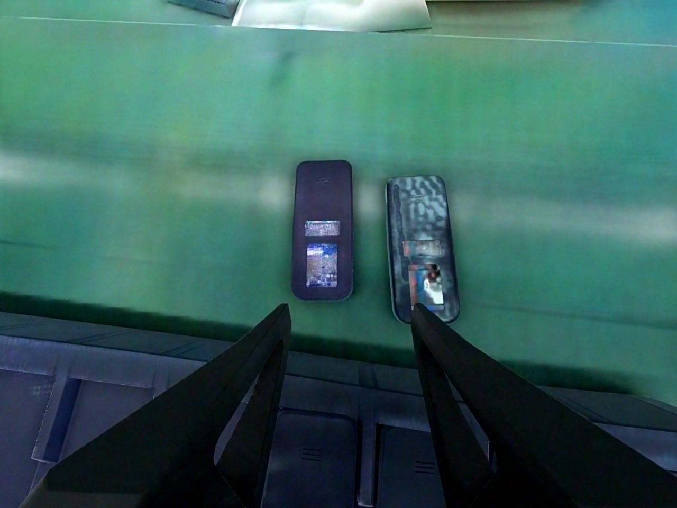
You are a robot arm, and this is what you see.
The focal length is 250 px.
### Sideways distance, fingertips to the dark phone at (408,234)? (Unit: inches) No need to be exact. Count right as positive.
2

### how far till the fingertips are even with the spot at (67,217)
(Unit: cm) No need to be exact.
12

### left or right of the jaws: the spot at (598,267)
right

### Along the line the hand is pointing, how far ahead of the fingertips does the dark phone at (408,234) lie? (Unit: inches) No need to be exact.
4

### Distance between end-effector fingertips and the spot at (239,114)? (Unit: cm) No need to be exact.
23

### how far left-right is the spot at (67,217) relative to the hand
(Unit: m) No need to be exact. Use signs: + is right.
-0.26

